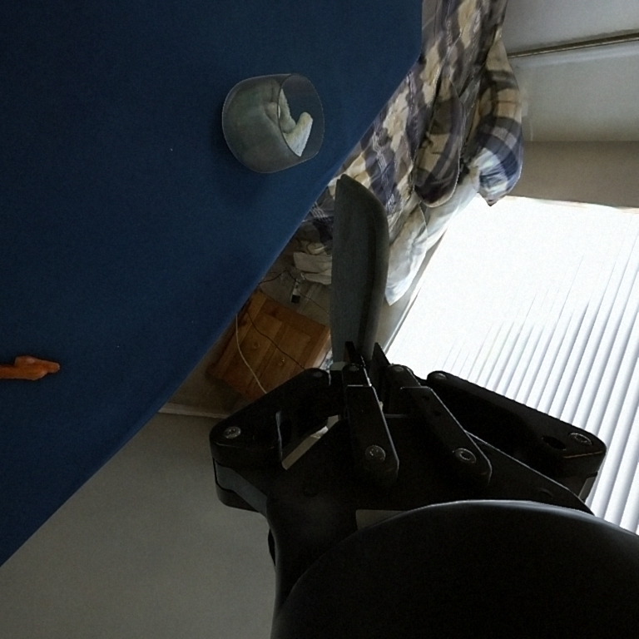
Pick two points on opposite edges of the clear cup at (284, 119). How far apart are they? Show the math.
True span ≈ 11.4 cm
Opposite edges: (223, 132), (323, 112)
Span in pixels = √((323 − 223)² + (132 − 112)²) = 102 px
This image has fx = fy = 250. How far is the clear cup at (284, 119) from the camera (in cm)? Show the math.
Depth = focal length × true span ÷ span in pixels = 250 × 11.4 ÷ 102 = 27.9 cm
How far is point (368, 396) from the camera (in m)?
0.095
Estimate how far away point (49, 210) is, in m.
0.217
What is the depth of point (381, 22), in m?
0.446
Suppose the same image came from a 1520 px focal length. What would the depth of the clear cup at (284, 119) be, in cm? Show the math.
Depth = focal length × true span ÷ span in pixels = 1520 × 11.4 ÷ 102 = 169.9 cm
